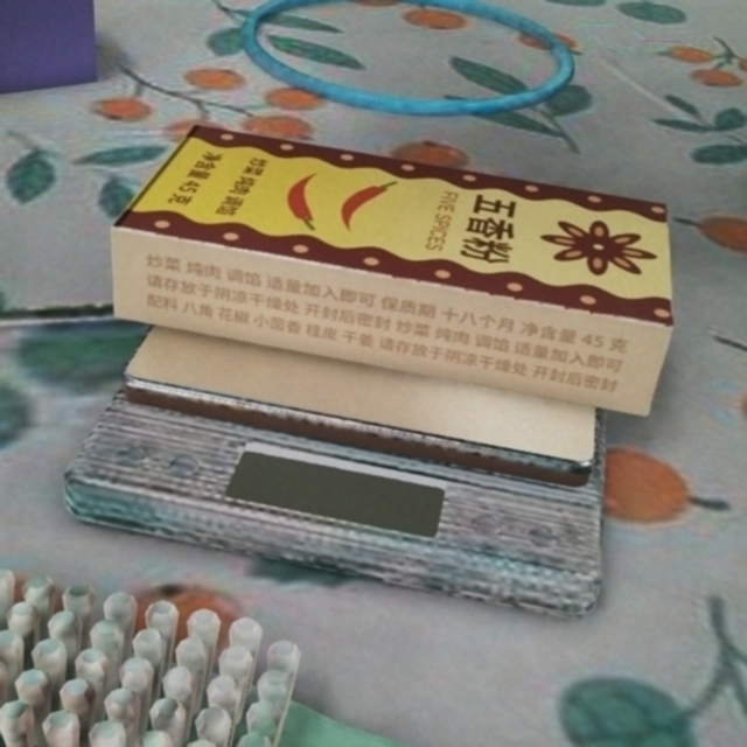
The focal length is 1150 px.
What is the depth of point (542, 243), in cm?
25.2
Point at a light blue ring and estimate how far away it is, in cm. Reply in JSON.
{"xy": [487, 106], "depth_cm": 40.6}
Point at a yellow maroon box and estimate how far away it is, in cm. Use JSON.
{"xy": [258, 227], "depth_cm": 24.6}
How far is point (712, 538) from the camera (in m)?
0.236
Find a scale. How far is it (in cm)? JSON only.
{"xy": [318, 420], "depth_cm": 23.3}
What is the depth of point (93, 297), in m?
0.291
